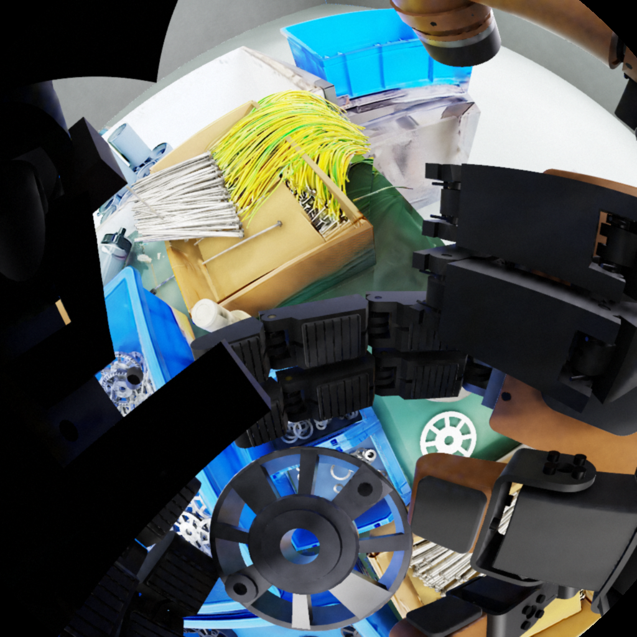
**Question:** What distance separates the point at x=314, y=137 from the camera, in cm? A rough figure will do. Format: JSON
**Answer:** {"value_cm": 36}

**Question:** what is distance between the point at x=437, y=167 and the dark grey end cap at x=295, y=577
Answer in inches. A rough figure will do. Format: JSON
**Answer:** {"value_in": 5}

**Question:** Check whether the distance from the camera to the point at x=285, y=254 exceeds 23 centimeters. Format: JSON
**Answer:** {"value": true}

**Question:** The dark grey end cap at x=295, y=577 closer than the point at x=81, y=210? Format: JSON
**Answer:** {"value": false}

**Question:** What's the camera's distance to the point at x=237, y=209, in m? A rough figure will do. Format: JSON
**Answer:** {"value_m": 0.40}

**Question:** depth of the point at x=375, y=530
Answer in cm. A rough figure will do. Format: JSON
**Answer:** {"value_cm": 25}

